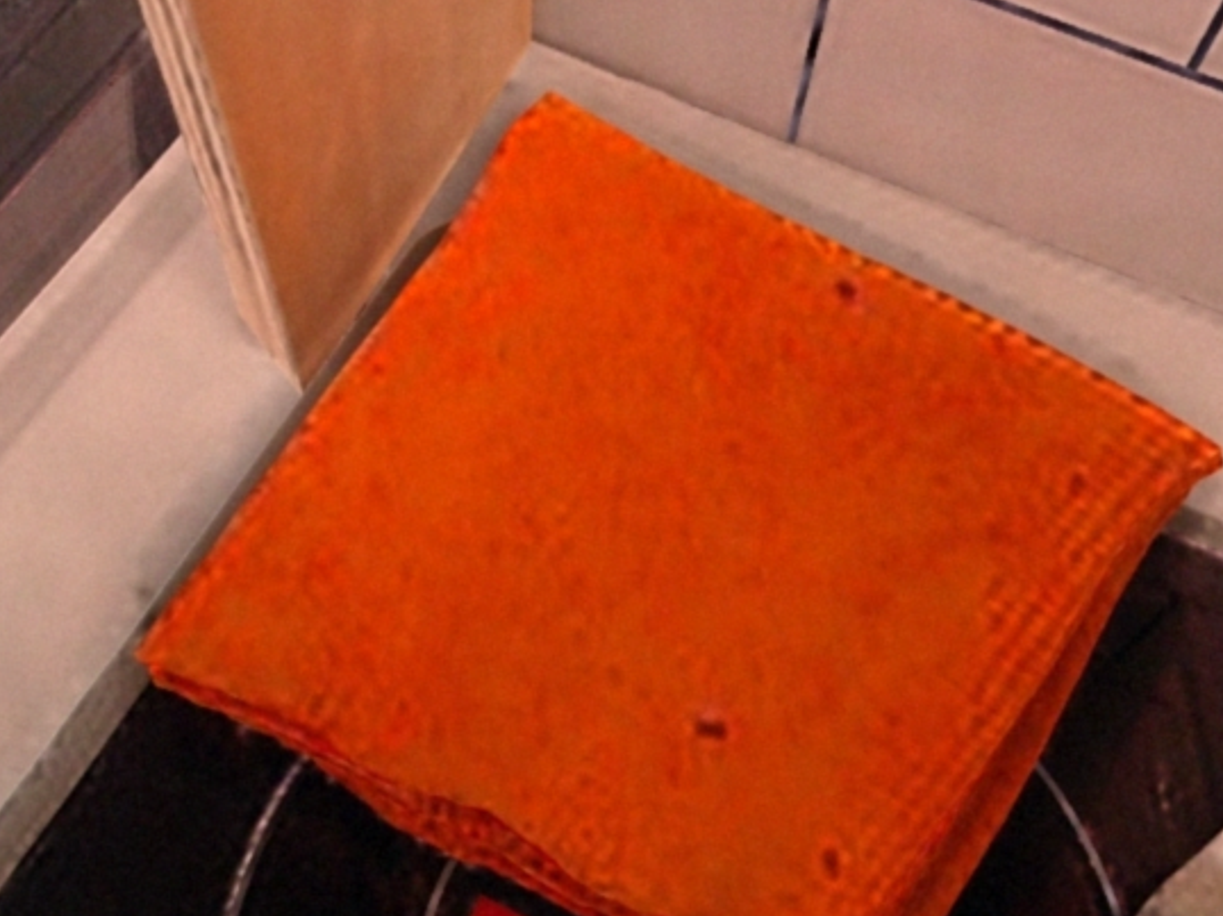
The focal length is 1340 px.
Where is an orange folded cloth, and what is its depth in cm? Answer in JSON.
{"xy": [774, 723], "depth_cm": 15.9}
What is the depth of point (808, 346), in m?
0.183
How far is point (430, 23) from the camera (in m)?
0.186
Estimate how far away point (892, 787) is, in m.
0.154
